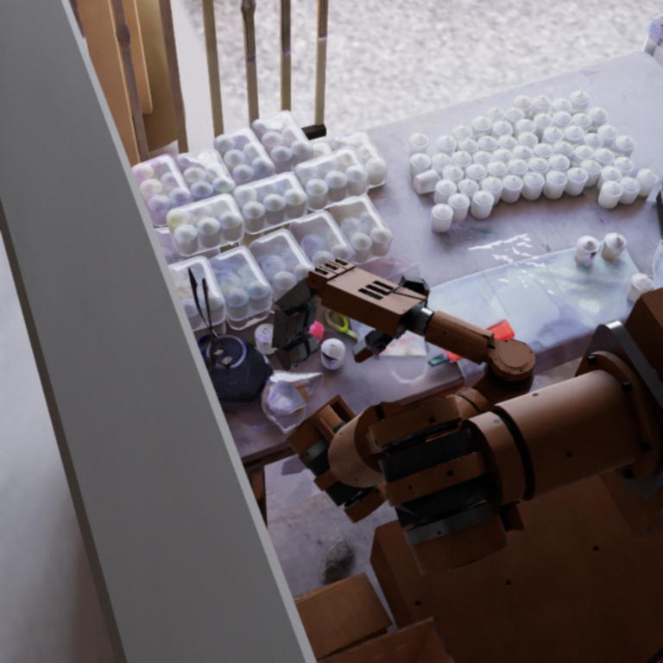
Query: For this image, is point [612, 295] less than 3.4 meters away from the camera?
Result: yes
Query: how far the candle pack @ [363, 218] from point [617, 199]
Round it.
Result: 0.5 meters
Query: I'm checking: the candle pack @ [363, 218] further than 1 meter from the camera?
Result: yes
